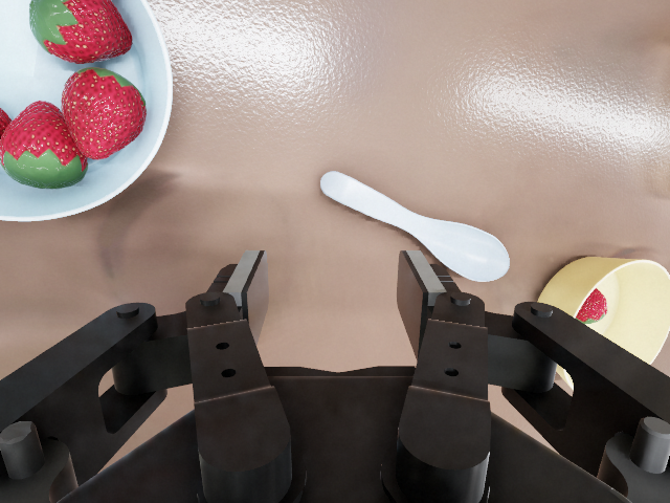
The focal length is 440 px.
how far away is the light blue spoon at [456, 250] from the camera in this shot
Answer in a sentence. The distance from the camera to the light blue spoon at [456, 250] is 12.6 in.
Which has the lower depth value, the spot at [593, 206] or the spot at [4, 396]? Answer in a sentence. Between the spot at [593, 206] and the spot at [4, 396], the one that comes first in depth is the spot at [4, 396].
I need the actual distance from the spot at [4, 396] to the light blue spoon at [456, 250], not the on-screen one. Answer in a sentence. Going straight from the spot at [4, 396] to the light blue spoon at [456, 250] covers 11.2 in.
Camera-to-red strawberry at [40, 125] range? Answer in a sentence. From where the picture was taken, the red strawberry at [40, 125] is about 7.4 in away.
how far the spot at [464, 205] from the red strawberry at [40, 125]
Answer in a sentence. The actual distance between the spot at [464, 205] and the red strawberry at [40, 125] is close to 10.0 in.
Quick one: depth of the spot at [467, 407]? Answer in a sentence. From the viewpoint of this photo, the spot at [467, 407] is 2.5 in away.
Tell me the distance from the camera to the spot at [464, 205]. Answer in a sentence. From where the picture was taken, the spot at [464, 205] is about 12.5 in away.
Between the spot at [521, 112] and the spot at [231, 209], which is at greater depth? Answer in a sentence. Ranking the spot at [521, 112] and the spot at [231, 209] by depth, the farther comes out as the spot at [521, 112].
